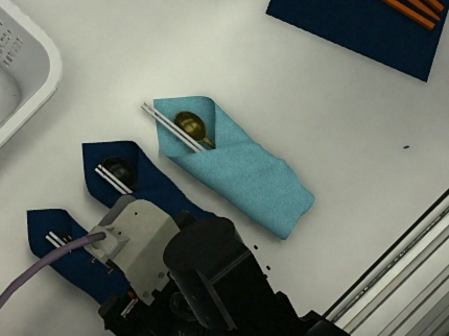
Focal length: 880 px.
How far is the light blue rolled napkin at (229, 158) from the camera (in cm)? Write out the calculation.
True size ≈ 19.7 cm
Edge pixels: (153, 101), (303, 214)
Size in the image = sqrt((303 - 153)^2 + (214 - 101)^2) = 188 px
Distance from the camera = focal length * true size / size in the image = 880 * 19.7 / 188 = 92.2 cm
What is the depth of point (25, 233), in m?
0.88
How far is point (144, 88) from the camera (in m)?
0.94
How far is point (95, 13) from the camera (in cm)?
95.2
